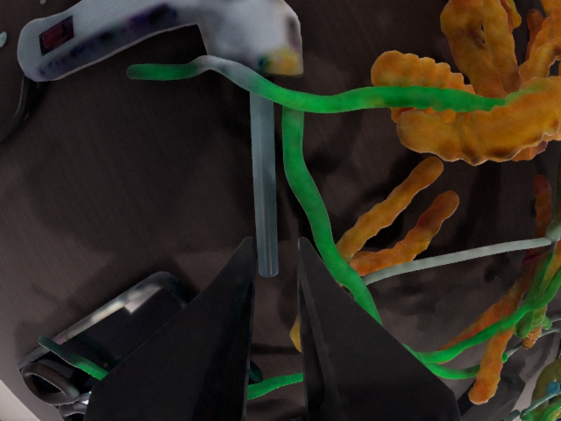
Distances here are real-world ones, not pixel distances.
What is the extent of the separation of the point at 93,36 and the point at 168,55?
0.102ft

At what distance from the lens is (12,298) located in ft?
0.354

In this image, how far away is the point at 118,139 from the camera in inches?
3.86

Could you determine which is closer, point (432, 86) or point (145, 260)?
point (432, 86)

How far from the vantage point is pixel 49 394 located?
11.1 cm

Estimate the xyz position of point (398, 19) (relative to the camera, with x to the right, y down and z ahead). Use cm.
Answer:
(5.1, -8.2, 9.7)

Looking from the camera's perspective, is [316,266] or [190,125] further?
[190,125]

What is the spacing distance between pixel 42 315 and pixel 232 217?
125mm

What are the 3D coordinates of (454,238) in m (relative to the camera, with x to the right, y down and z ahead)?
(0.087, 0.014, 0.125)

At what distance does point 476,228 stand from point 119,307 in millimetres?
173

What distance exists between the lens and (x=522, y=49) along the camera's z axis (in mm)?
104

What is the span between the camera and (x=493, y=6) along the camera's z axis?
61 millimetres

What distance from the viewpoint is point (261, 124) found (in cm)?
8.9

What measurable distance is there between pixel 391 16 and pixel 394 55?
51mm

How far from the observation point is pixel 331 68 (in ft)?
0.330

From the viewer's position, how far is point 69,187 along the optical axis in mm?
100
